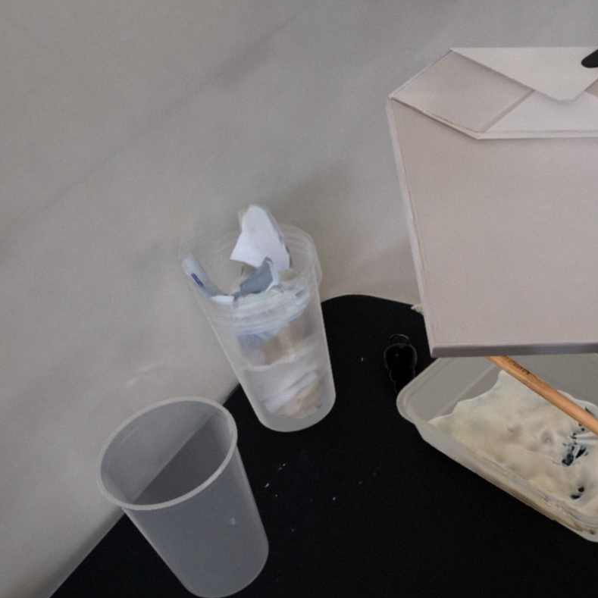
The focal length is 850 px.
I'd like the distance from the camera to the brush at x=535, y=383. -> 54.9 cm
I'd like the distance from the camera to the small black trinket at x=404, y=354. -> 64.2 cm
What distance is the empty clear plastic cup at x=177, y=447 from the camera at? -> 53.8 cm
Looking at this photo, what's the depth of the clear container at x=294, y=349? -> 57.7 cm
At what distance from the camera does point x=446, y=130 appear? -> 41.0 cm
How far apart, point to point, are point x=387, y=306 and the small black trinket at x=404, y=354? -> 8.7 cm
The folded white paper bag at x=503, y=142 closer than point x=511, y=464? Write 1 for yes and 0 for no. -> 1
